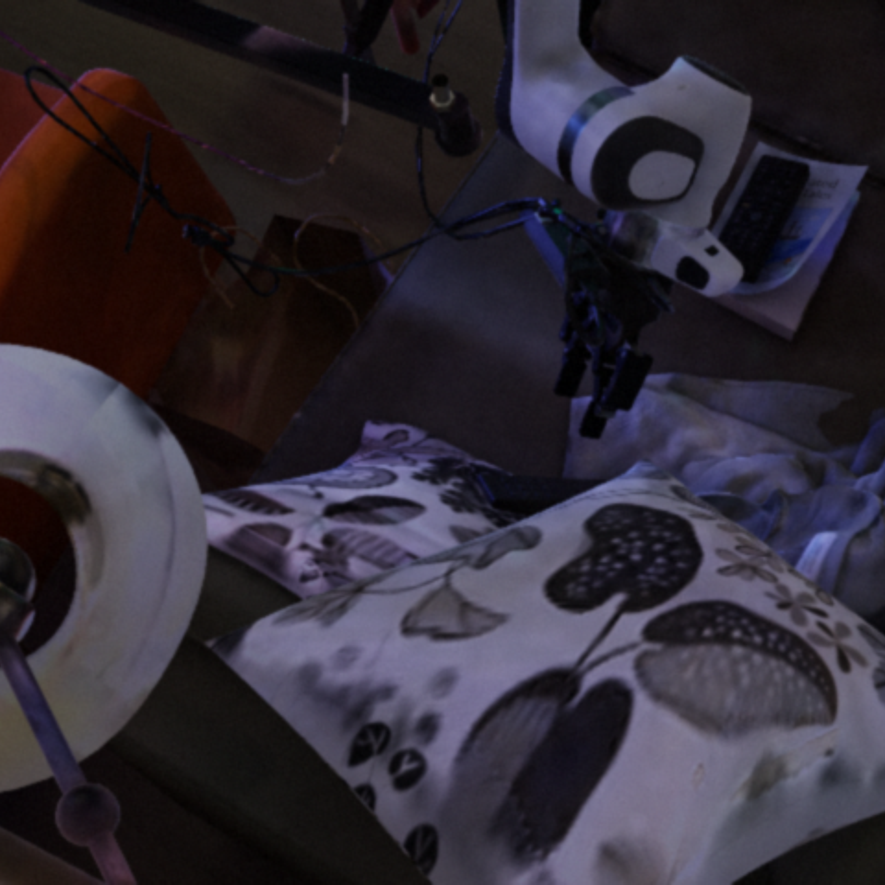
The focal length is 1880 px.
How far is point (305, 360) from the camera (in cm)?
238.8
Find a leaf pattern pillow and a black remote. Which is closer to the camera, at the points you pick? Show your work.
Leaf pattern pillow: at (592, 624), depth ~ 138.6 cm
Black remote: at (771, 176), depth ~ 198.0 cm
Compare the depths: 138.6 < 198.0
Answer: leaf pattern pillow
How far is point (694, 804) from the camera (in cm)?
129.6
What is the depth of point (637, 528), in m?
1.483
